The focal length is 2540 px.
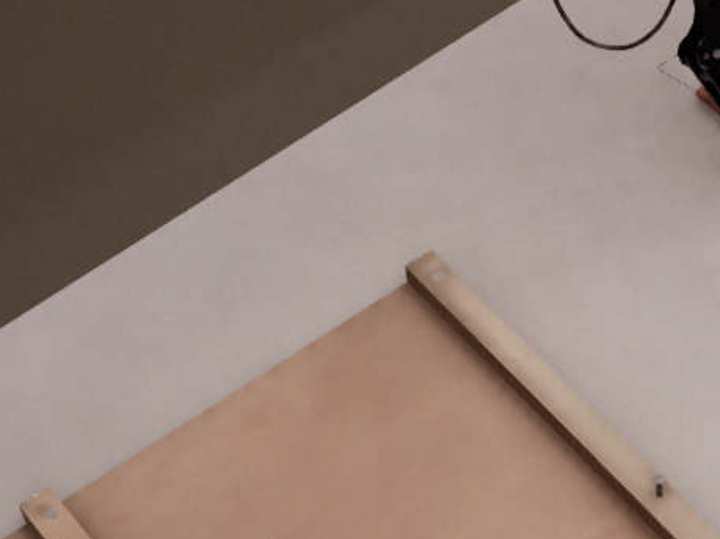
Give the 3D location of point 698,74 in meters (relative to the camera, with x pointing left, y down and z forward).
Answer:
(-0.204, -0.118, 1.532)

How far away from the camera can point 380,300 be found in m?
1.545

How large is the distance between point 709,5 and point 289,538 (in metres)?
0.400

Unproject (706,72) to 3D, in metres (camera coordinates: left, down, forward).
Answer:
(-0.207, -0.117, 1.518)

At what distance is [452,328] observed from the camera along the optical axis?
5.002 ft

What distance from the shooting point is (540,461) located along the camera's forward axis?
1453 mm

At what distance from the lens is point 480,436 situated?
57.86 inches

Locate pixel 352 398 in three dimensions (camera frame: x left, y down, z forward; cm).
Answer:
(0.5, 7.6, 149.9)

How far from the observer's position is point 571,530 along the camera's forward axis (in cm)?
142.0

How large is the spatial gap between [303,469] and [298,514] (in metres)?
0.032

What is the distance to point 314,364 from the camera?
1519 millimetres

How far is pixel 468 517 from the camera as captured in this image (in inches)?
56.44

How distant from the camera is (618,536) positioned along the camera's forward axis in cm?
141.3

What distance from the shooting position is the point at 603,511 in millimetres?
1426
